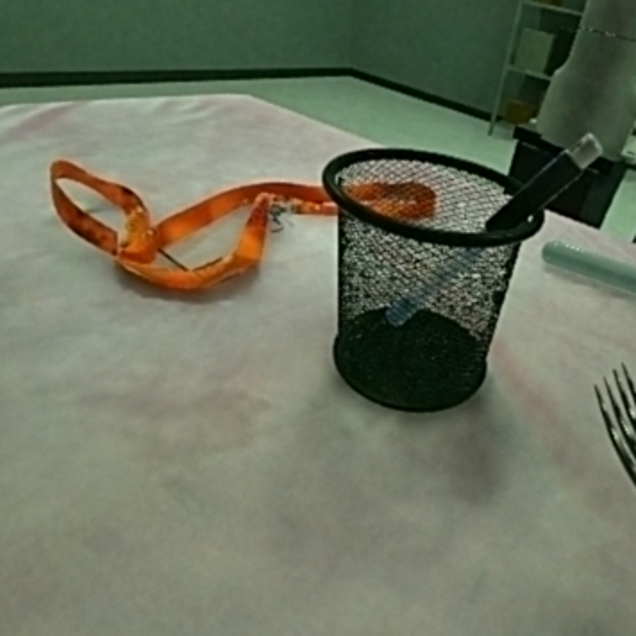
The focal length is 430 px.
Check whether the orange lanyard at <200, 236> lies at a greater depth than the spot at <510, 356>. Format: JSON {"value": true}
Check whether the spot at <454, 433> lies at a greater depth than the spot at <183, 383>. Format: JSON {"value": false}
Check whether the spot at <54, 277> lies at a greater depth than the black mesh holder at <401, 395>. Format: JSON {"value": true}
